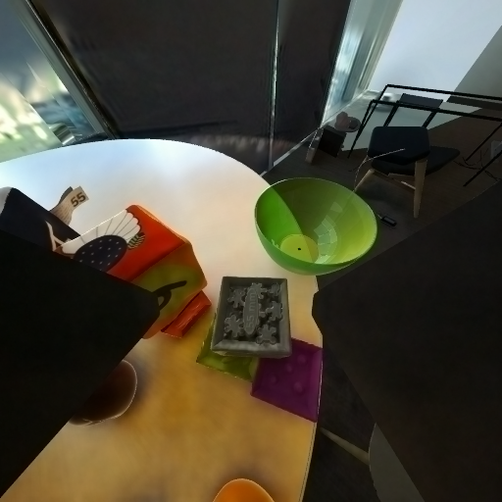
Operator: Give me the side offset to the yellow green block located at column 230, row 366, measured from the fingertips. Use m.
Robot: 0.011 m left
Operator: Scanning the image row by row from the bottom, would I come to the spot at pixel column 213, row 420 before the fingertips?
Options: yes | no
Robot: yes
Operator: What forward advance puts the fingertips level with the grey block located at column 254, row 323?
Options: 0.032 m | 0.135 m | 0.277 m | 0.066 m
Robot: 0.032 m
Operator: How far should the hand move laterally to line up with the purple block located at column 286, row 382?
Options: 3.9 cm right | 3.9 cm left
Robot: 3.9 cm right
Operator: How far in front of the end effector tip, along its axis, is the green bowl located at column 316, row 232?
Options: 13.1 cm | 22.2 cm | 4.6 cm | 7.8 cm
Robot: 22.2 cm
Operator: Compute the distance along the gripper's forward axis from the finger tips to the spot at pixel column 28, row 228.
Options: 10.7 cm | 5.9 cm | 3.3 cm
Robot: 5.9 cm
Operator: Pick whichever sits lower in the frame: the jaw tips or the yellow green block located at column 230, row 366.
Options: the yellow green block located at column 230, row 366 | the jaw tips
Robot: the yellow green block located at column 230, row 366
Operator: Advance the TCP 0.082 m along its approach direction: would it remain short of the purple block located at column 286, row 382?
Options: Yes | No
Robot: No
